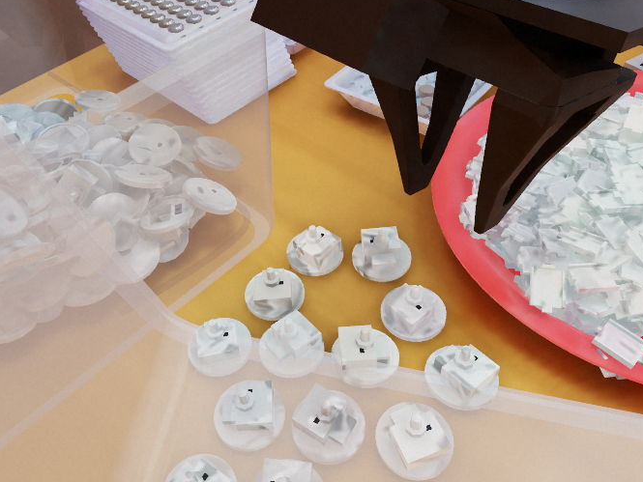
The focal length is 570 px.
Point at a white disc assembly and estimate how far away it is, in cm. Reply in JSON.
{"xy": [418, 310], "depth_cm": 27.8}
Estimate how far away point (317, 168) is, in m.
0.382
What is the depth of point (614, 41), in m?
0.155
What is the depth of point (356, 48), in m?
0.134
